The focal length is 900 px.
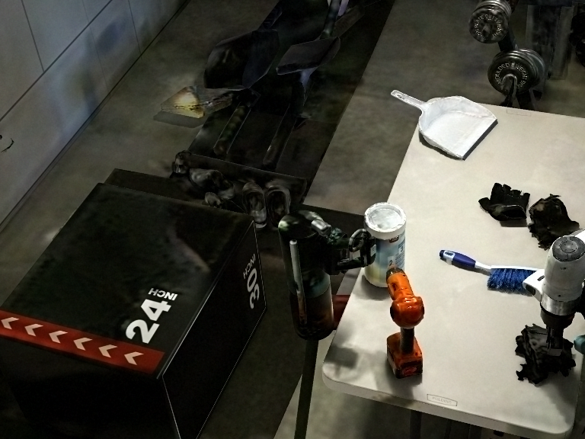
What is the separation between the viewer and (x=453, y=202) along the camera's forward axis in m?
2.64

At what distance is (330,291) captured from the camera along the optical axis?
7.592ft

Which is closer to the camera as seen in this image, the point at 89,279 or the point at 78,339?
the point at 78,339

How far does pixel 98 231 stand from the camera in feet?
10.45

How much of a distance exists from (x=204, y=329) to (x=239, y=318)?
30.6 centimetres

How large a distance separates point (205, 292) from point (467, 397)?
1.08m

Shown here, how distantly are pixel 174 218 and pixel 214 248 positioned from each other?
21.9 centimetres

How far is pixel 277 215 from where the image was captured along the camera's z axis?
3.81 metres

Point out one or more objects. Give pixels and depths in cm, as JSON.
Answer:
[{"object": "black glove", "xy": [543, 217], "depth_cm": 253.2}, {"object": "jumping box", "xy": [143, 357], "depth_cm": 276.5}, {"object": "black cylinder", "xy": [309, 255], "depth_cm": 216.9}, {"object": "orange cordless drill", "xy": [410, 306], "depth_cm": 203.1}, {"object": "white dustpan", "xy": [458, 128], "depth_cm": 288.7}]

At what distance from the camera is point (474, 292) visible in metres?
2.38

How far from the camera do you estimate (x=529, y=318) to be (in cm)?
230.3

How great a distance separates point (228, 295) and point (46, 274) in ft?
2.02

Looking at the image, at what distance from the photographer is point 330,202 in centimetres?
397.4

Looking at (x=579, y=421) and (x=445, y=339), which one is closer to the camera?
(x=445, y=339)

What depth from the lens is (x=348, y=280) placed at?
3.62m

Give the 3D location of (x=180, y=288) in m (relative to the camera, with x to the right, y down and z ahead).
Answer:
(-0.368, 0.226, 2.960)

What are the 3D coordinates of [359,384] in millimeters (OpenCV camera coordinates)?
(163, 400, 2189)

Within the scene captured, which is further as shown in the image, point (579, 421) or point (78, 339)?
point (78, 339)
